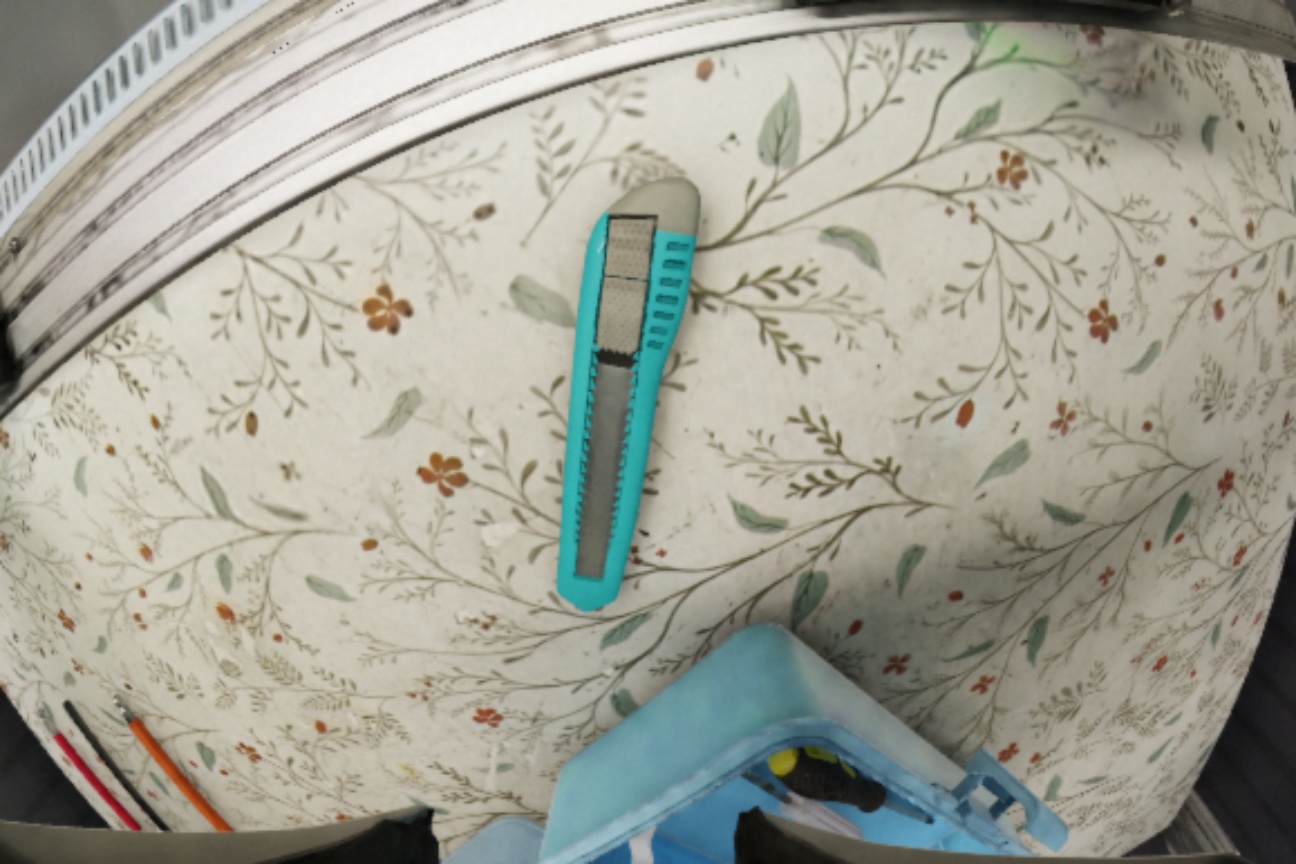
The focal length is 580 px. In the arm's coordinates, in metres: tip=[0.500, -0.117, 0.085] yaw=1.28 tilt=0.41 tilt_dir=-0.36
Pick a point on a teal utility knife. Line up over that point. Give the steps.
Teal utility knife: at (632, 245)
Spot straight below the gripper: (614, 520)
Offset right in the image: about 0.006 m
Offset up in the image: about 0.093 m
Image right, in the arm's axes = (cos(yaw), sin(yaw)) = (cos(1.28), sin(1.28)) = (0.287, 0.958)
Image up, in the arm's axes = (-sin(yaw), cos(yaw)) = (-0.958, 0.287)
Move = offset right * image right + offset up * image up = 0.006 * (0.287, 0.958) + 0.093 * (-0.958, 0.287) = (-0.087, 0.032) m
Target = tip + move = (0.500, -0.117) + (-0.087, 0.032) = (0.413, -0.085) m
Distance to move = sqrt((-0.087)^2 + 0.032^2) = 0.093 m
Lined up already (within 0.02 m)? 0.093 >= 0.02, so no
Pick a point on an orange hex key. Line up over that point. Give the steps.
Orange hex key: at (155, 755)
Spot straight below the gripper: (614, 520)
Offset right in the image: about -0.325 m
Offset up in the image: about -0.208 m
Image right, in the arm's axes = (cos(yaw), sin(yaw)) = (cos(1.28), sin(1.28)) = (0.287, 0.958)
Image up, in the arm's axes = (-sin(yaw), cos(yaw)) = (-0.958, 0.287)
Move = offset right * image right + offset up * image up = -0.325 * (0.287, 0.958) + (-0.208) * (-0.958, 0.287) = (0.106, -0.371) m
Target = tip + move = (0.500, -0.117) + (0.106, -0.371) = (0.606, -0.488) m
Distance to move = sqrt(0.106^2 + (-0.371)^2) = 0.386 m
Lined up already (within 0.02 m)? 0.386 >= 0.02, so no
